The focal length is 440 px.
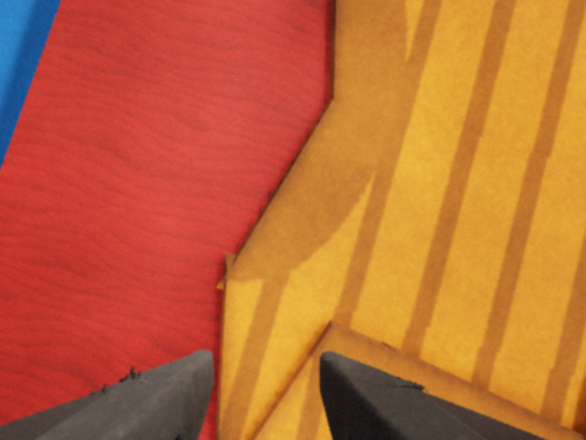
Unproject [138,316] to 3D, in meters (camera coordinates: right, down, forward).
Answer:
(-0.055, 0.035, 0.153)

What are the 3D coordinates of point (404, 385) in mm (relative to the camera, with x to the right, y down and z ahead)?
(20, 31, 81)

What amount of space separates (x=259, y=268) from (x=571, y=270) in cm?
11.0

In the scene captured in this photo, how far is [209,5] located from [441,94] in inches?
3.67

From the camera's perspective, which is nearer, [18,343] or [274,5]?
[18,343]

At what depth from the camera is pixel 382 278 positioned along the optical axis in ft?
0.51

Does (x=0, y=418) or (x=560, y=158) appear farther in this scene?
(x=560, y=158)

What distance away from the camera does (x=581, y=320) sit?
0.16 metres

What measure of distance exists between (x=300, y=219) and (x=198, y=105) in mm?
58

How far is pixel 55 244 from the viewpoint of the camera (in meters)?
0.15

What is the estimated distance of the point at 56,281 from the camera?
15.3 centimetres

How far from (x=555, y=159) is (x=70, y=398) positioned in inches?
7.56

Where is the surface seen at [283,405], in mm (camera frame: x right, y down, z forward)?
(-3, 61, 143)

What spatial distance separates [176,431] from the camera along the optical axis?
83 millimetres

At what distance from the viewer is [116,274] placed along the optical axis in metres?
0.15

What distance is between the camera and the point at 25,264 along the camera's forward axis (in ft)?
0.50

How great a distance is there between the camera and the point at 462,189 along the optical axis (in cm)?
16.2

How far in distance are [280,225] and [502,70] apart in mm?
100

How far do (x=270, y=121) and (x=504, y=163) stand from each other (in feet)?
0.28

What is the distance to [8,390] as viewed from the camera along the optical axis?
14.7cm

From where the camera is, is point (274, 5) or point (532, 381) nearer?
point (532, 381)
